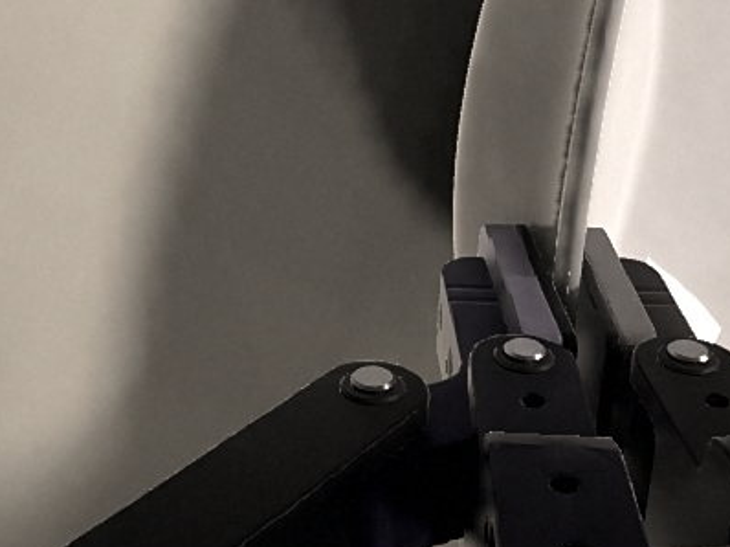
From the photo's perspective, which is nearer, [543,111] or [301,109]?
[543,111]

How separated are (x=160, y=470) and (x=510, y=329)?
0.069 metres

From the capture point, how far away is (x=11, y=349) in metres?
0.148

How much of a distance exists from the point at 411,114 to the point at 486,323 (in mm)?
96

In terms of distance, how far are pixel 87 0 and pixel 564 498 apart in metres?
0.094

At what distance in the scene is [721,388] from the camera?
0.405ft

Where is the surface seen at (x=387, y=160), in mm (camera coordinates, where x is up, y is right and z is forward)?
(23, 5, 227)

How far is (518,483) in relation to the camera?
0.322 ft

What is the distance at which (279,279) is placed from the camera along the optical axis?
0.659ft

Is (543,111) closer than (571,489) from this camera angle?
No

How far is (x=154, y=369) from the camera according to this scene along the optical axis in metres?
0.175

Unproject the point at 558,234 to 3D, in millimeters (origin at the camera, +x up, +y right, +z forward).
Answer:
(5, 26, 148)

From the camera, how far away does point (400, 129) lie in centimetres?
22.9

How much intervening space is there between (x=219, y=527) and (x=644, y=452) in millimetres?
55

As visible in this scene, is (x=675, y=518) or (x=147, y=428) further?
(x=147, y=428)

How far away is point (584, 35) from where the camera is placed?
0.504 ft

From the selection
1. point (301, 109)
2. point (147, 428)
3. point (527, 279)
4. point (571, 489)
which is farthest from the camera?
point (301, 109)

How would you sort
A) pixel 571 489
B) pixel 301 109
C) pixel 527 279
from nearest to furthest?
pixel 571 489
pixel 527 279
pixel 301 109

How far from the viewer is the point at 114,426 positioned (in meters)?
0.169

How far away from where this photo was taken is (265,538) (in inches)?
3.94

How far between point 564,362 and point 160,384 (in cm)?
7.5

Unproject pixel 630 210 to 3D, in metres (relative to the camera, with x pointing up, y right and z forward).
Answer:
(0.017, 0.073, 0.302)

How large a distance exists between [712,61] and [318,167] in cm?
15.5
